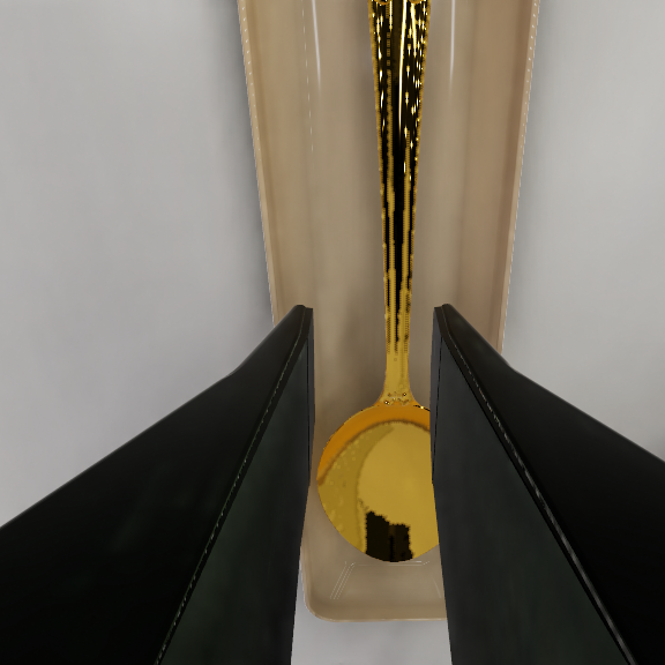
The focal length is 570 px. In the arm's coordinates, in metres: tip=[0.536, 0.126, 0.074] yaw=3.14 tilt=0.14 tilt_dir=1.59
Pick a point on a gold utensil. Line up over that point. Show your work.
Gold utensil: at (375, 458)
Where the gripper would land: (370, 288)
Error right in the image ≈ 0.001 m
Error up in the image ≈ -0.051 m
Image right, in the arm's axes = (cos(yaw), sin(yaw)) = (cos(3.14), sin(3.14)) = (-1.000, 0.002)
Image up, in the arm's axes = (-sin(yaw), cos(yaw)) = (-0.002, -1.000)
Move = error right × image right + error up × image up = 0.001 × (-1.000, 0.002) + (-0.051) × (-0.002, -1.000) = (-0.001, 0.051) m
New position = tip + move = (0.536, 0.126) + (-0.001, 0.051) = (0.535, 0.177) m
Distance to move = √((-0.001)² + 0.051²) = 0.051 m
Lined up before moving (within 0.02 m)? 0.051 ≥ 0.02, so no
